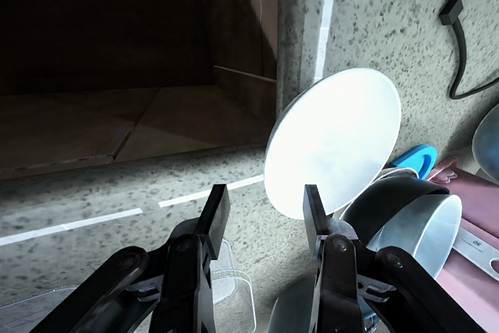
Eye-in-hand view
Q1. For the black power cord seen at x=451, y=14, what's the left/right correction for the gripper?
A1. right: 0.186 m

Q2. For the white utensil seen at x=483, y=251, what's the left/right correction for the gripper?
A2. right: 0.316 m

Q3. For the white bowl seen at x=335, y=113, what's the left/right correction for the gripper?
A3. right: 0.065 m

Q4. For the dark brown panel seen at x=244, y=43, what's the left/right correction for the gripper?
A4. left: 0.051 m

Q5. For point x=496, y=39, what's the left/right correction for the gripper?
A5. right: 0.313 m

Q6. For point x=293, y=43, what's the left/right correction for the gripper?
A6. right: 0.022 m

Q7. Work out how far the white bowl seen at x=335, y=113 is from the camera's viewpoint.
A7. around 0.173 m

